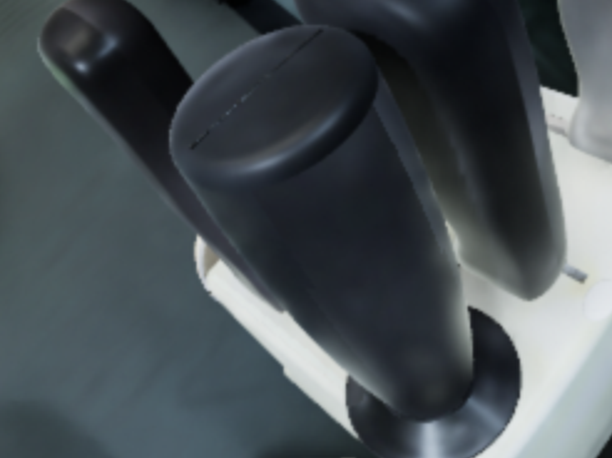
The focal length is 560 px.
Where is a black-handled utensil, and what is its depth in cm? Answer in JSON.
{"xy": [272, 185], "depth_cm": 3.1}
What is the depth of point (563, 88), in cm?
23.0
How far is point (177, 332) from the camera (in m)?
0.203
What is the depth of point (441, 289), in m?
0.045
